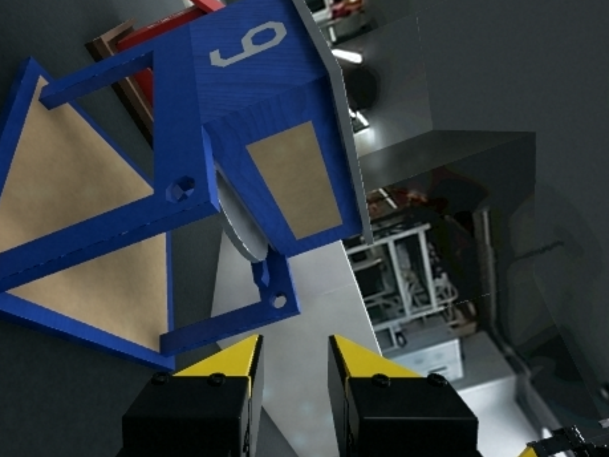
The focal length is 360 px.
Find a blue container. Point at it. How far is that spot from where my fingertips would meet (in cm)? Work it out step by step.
Where the fingertips would meet: at (292, 361), depth ~ 11.8 cm
Blue container: at (266, 112), depth ~ 15.3 cm
Ahead = object depth - fingertip depth = 15.3 - 11.8 = 3.5 cm
Right of the fingertips ~ -1.1 cm
Down from the fingertips ~ -9.2 cm
Distance = sqrt(ahead**2 + right**2 + down**2) = sqrt(3.5**2 + (-1.1)**2 + (-9.2)**2) = 9.9 cm
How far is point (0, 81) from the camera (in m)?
0.195
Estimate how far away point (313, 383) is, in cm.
39.4
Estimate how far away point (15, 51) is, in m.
0.215
